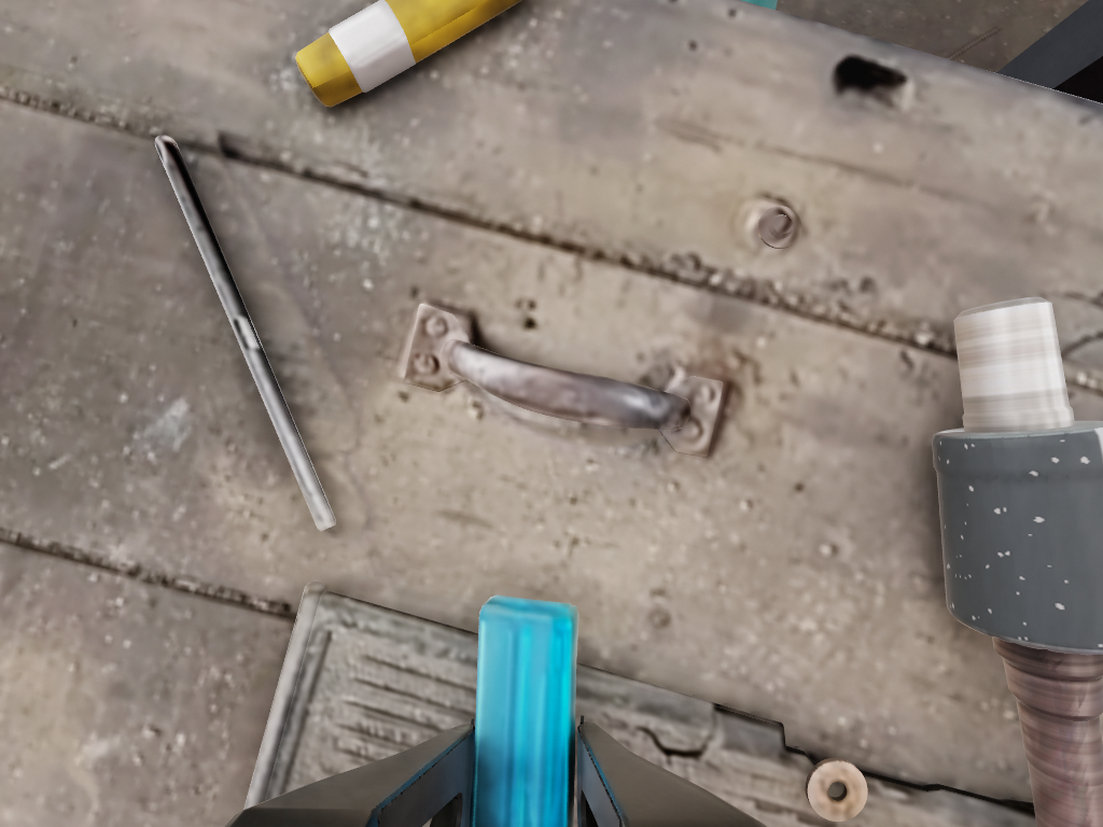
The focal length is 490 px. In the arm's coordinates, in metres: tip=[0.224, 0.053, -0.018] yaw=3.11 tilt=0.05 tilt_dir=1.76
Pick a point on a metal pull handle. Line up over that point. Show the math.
Metal pull handle: at (680, 422)
Spot straight below the gripper: (529, 700)
Error right in the picture ≈ 0.046 m
Error up in the picture ≈ 0.086 m
Picture right, in the arm's axes = (cos(yaw), sin(yaw)) = (cos(3.11), sin(3.11)) = (-1.000, 0.032)
Picture up, in the arm's axes = (-sin(yaw), cos(yaw)) = (-0.032, -1.000)
Move = error right * picture right + error up * picture up = 0.046 * (-1.000, 0.032) + 0.086 * (-0.032, -1.000) = (-0.049, -0.085) m
Goal = tip + move = (0.224, 0.053) + (-0.049, -0.085) = (0.175, -0.032) m
Length of the move = sqrt((-0.049)^2 + (-0.085)^2) = 0.098 m
Already lined up (within 0.02 m)? 0.098 >= 0.02, so no
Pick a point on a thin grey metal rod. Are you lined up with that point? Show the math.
Thin grey metal rod: at (271, 389)
Spot straight below the gripper: (529, 700)
Error right in the picture ≈ -0.079 m
Error up in the picture ≈ 0.096 m
Picture right, in the arm's axes = (cos(yaw), sin(yaw)) = (cos(3.11), sin(3.11)) = (-1.000, 0.032)
Picture up, in the arm's axes = (-sin(yaw), cos(yaw)) = (-0.032, -1.000)
Move = error right * picture right + error up * picture up = -0.079 * (-1.000, 0.032) + 0.096 * (-0.032, -1.000) = (0.076, -0.099) m
Goal = tip + move = (0.224, 0.053) + (0.076, -0.099) = (0.300, -0.046) m
Length of the move = sqrt(0.076^2 + (-0.099)^2) = 0.125 m
Lined up (within 0.02 m)? 0.125 >= 0.02, so no
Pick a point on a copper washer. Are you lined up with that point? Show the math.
Copper washer: at (847, 771)
Spot straight below the gripper: (529, 700)
Error right in the picture ≈ 0.097 m
Error up in the picture ≈ -0.021 m
Picture right, in the arm's axes = (cos(yaw), sin(yaw)) = (cos(3.11), sin(3.11)) = (-1.000, 0.032)
Picture up, in the arm's axes = (-sin(yaw), cos(yaw)) = (-0.032, -1.000)
Move = error right * picture right + error up * picture up = 0.097 * (-1.000, 0.032) + (-0.021) * (-0.032, -1.000) = (-0.096, 0.024) m
Goal = tip + move = (0.224, 0.053) + (-0.096, 0.024) = (0.128, 0.077) m
Length of the move = sqrt((-0.096)^2 + 0.024^2) = 0.099 m
Lined up (within 0.02 m)? 0.099 >= 0.02, so no
